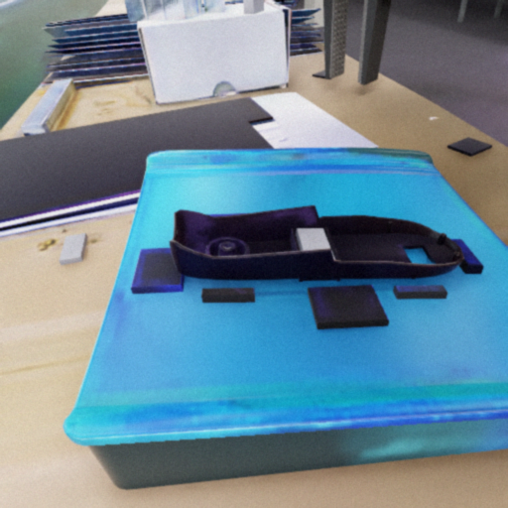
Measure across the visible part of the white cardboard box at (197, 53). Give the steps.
True size ≈ 13.1 cm
Opposite edges: (144, 60), (290, 41)
Apparent size = √((290 - 144)² + (60 - 41)²) = 147 px
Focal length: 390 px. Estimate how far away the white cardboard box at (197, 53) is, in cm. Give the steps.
Depth = focal length × true size / apparent size = 390 × 13.1 / 147 = 34.8 cm
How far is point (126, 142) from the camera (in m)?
0.285
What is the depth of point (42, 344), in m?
0.148
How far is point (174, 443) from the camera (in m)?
0.092
